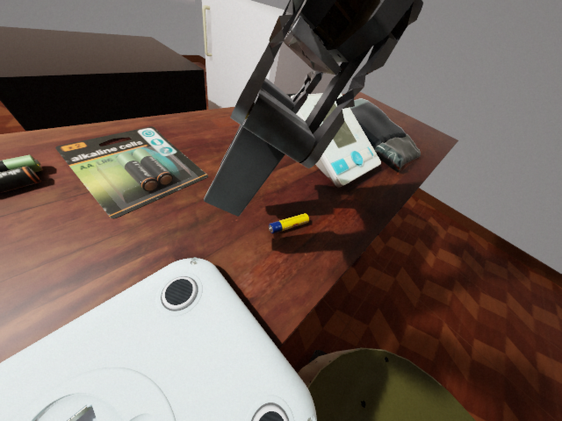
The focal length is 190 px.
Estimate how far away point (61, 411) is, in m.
0.08
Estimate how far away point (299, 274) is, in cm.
16.2
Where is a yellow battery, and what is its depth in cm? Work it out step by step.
Location: (289, 223)
Opposite edges: (268, 229), (309, 217)
Span in the image = √((309 − 268)² + (229 − 217)²) = 43 px
Physical span ≈ 4.5 cm
Distance from the camera = focal length × physical span / span in the image = 190 × 4.5 / 43 = 19.9 cm
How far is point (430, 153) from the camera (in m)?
0.41
